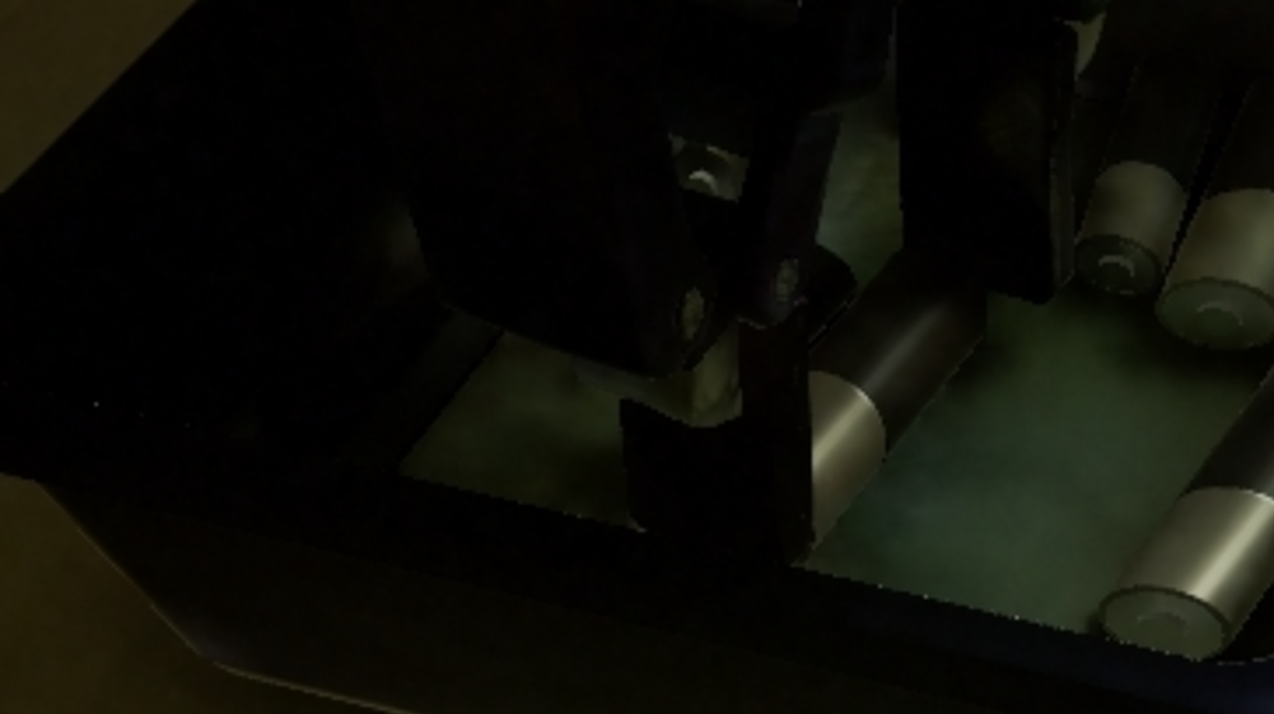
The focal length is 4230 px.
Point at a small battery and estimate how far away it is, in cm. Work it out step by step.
Location: (1149, 211)
Endpoints: (1102, 159), (1189, 188)
Size in the image = √((1189 - 1102)² + (188 - 159)²) = 92 px
Real size ≈ 1.2 cm
Distance from the camera = focal length · real size / size in the image = 4230 · 1.2 / 92 = 55.2 cm
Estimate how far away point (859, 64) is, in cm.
43.6
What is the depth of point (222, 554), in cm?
45.2
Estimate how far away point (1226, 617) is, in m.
0.471
